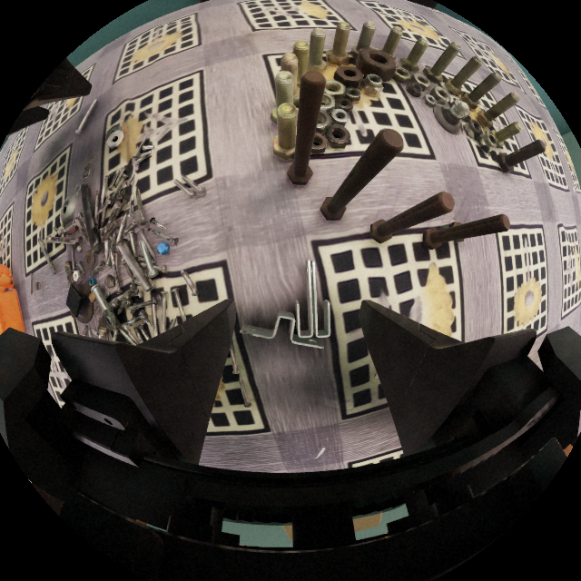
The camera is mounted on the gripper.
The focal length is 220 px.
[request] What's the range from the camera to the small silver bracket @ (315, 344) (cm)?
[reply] 12.4
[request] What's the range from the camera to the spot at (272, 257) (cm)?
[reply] 13.6
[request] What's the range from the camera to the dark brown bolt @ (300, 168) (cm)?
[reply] 11.4
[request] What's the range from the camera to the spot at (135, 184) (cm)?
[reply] 13.0
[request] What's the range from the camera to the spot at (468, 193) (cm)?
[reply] 13.3
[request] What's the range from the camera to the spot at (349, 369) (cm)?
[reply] 14.3
